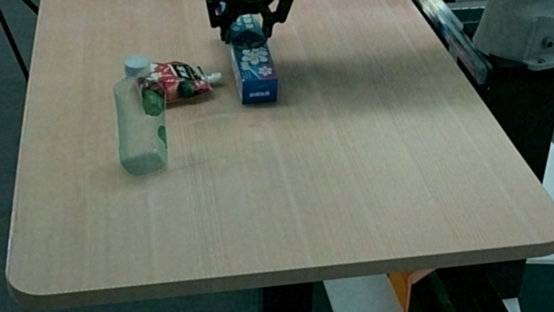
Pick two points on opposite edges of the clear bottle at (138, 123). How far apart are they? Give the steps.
True size ≈ 6.5 cm
Opposite edges: (117, 125), (165, 121)
Apparent size = √((165 - 117)² + (125 - 121)²) = 48 px
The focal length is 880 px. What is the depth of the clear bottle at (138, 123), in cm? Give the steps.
Depth = focal length × true size / apparent size = 880 × 6.5 / 48 = 119.2 cm
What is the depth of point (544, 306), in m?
2.004
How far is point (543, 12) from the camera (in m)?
1.450
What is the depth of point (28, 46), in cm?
299.5
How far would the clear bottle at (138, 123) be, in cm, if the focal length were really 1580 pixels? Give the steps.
Depth = focal length × true size / apparent size = 1580 × 6.5 / 48 = 214.0 cm
